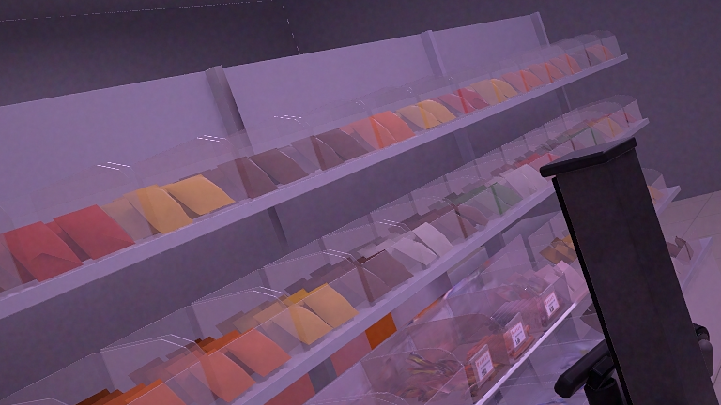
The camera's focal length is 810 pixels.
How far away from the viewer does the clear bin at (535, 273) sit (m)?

Roughly 2.5 metres.

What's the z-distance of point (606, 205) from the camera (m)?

Roughly 1.3 metres.

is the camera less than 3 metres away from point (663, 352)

Yes.

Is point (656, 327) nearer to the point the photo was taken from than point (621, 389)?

Yes.

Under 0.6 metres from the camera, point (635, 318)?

No.

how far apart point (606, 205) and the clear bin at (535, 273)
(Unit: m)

Roughly 1.2 metres.

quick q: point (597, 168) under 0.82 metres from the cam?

No.

